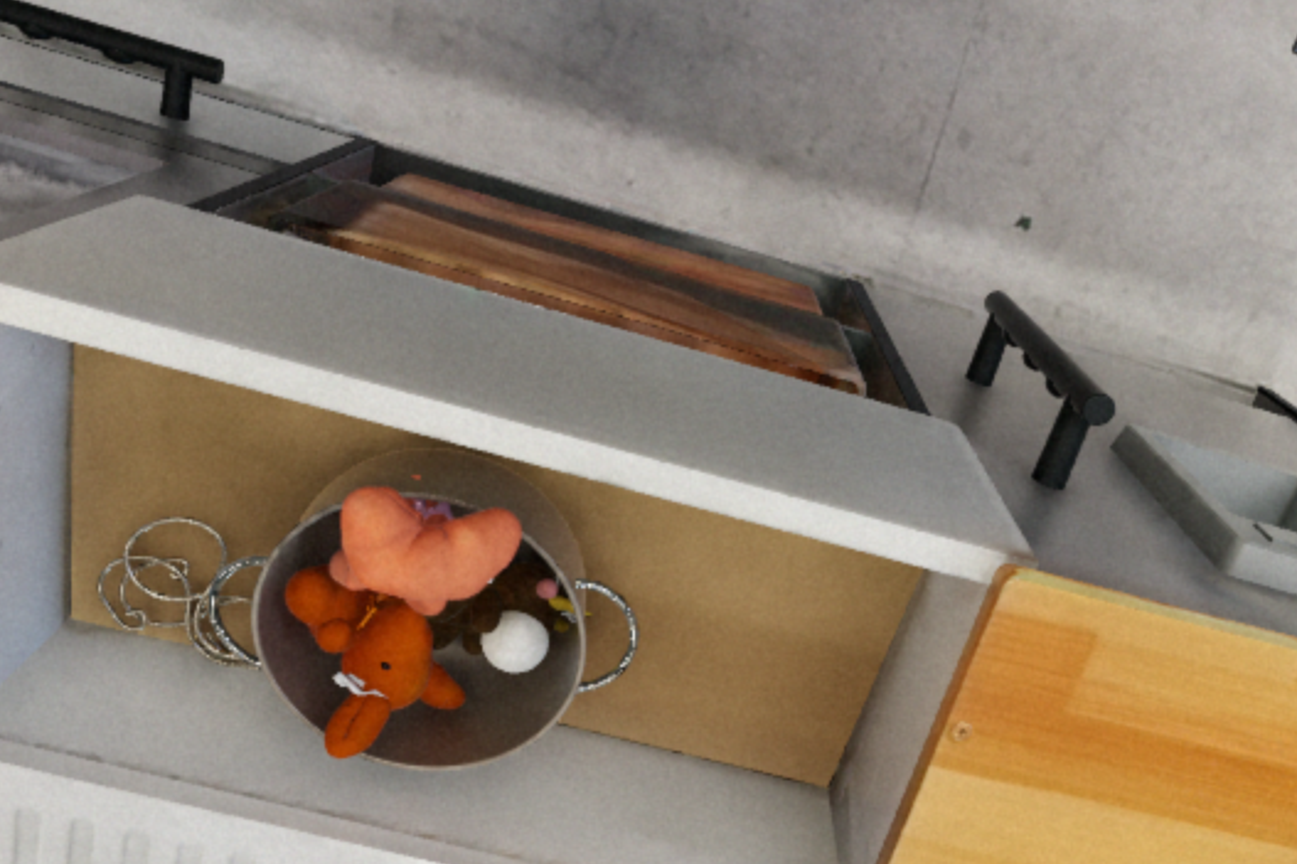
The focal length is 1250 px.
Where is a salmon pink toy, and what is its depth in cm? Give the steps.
Location: (441, 550)
Endpoints: (339, 538), (504, 569)
Apparent size = sqrt((504 - 339)**2 + (569 - 538)**2) = 168 px
True size ~ 5.2 cm
Distance = focal length * true size / apparent size = 1250 * 5.2 / 168 = 38.7 cm
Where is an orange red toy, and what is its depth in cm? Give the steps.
Location: (375, 646)
Endpoints: (321, 563), (391, 712)
Apparent size = sqrt((391 - 321)**2 + (712 - 563)**2) = 165 px
True size ~ 6.0 cm
Distance = focal length * true size / apparent size = 1250 * 6.0 / 165 = 45.5 cm
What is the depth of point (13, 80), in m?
0.687
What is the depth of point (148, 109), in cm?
71.8
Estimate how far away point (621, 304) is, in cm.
60.2
